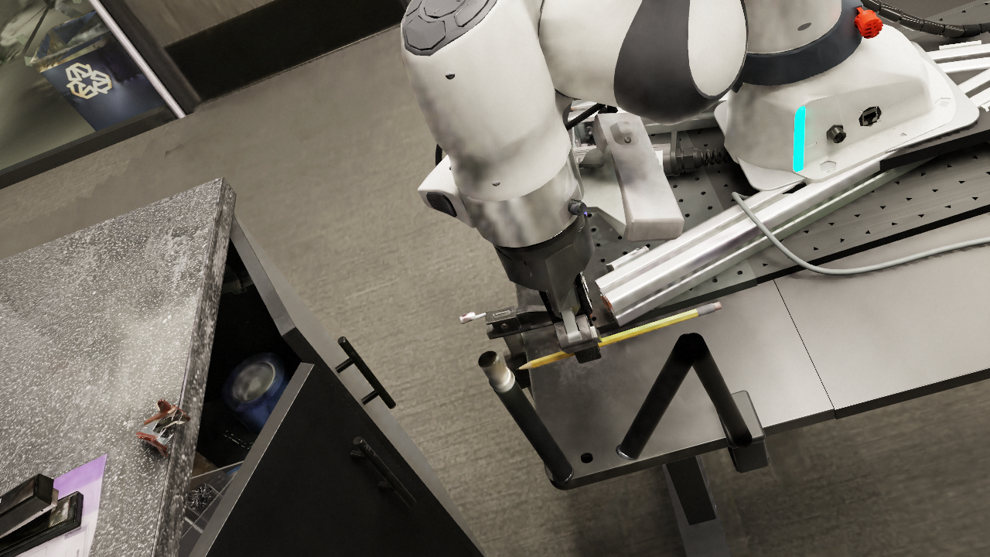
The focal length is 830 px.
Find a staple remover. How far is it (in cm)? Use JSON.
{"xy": [158, 422], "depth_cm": 84.4}
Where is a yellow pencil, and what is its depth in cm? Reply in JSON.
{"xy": [608, 339], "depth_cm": 74.2}
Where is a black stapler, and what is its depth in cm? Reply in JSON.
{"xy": [35, 514], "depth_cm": 79.4}
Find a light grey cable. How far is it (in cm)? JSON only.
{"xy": [739, 196], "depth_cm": 86.8}
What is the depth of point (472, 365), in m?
1.931
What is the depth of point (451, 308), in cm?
207.7
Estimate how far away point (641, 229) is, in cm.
57.6
